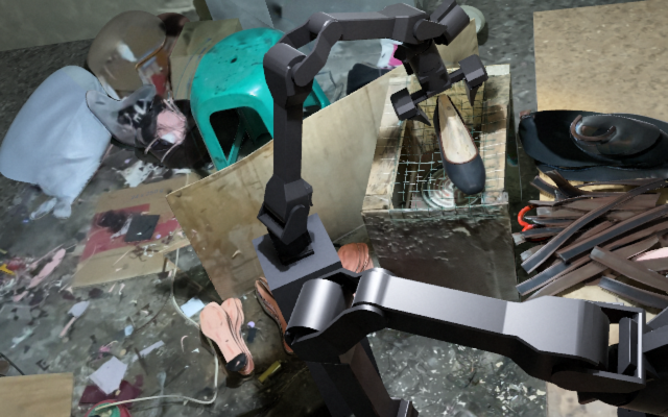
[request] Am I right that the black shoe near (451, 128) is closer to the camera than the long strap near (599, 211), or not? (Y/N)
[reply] N.
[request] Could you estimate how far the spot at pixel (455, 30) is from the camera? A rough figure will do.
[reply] 4 feet.
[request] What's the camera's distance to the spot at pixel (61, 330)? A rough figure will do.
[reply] 7 feet.
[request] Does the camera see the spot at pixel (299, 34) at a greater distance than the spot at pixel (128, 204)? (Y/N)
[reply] N.
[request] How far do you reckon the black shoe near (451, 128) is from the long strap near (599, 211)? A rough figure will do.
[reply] 1 foot.
